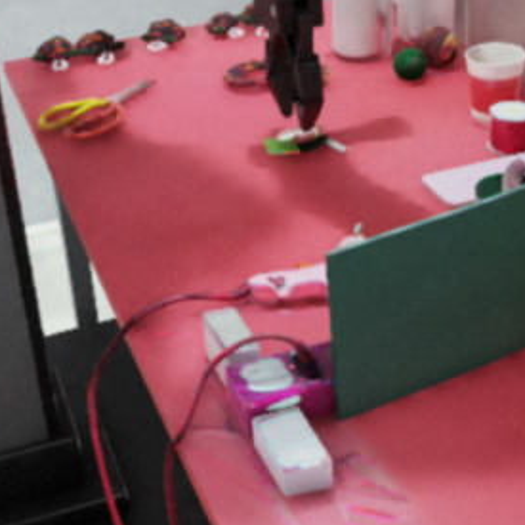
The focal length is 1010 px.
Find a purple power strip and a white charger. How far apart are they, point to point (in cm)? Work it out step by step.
Purple power strip: pixel (314, 399), depth ≈ 79.4 cm
White charger: pixel (293, 461), depth ≈ 73.2 cm
Offset in the image plane ≈ 3.8 cm
Depth offset = 79.4 - 73.2 = 6.2 cm
Distance = √(offset in the image plane² + depth offset²) = √(3.8² + 6.2²) = 7.3 cm
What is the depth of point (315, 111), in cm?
116.3
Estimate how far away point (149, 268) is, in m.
1.02
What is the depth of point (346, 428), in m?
0.80
